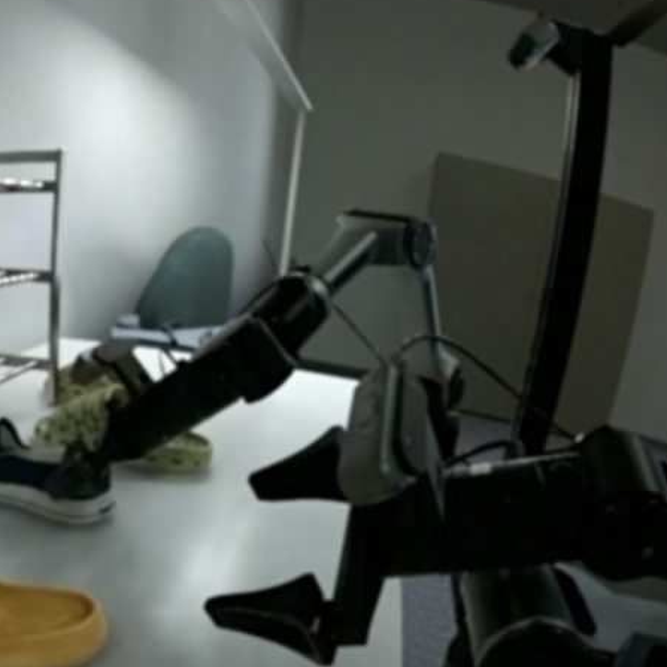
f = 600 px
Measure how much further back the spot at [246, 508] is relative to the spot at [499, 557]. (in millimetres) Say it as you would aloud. Three hundred sixty-five millimetres
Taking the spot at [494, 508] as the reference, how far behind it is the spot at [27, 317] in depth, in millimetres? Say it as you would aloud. Nine hundred thirty-eight millimetres
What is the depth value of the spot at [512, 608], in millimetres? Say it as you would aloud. Two hundred eighty-one millimetres
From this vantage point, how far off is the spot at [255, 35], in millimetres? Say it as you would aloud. One thousand four hundred thirty-six millimetres
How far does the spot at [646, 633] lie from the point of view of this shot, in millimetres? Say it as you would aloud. Two hundred eighty-one millimetres
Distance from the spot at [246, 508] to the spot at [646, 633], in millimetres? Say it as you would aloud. Four hundred sixty-seven millimetres
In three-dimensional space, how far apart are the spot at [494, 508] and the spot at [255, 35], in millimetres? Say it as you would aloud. One thousand four hundred fifty-six millimetres
